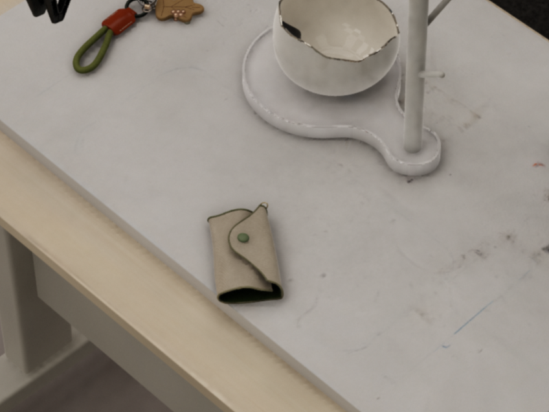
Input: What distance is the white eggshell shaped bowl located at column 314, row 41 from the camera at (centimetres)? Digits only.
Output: 261
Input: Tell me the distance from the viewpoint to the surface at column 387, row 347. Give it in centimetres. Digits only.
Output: 236
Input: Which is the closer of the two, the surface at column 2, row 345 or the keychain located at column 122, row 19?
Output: keychain located at column 122, row 19
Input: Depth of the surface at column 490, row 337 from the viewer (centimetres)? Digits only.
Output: 237
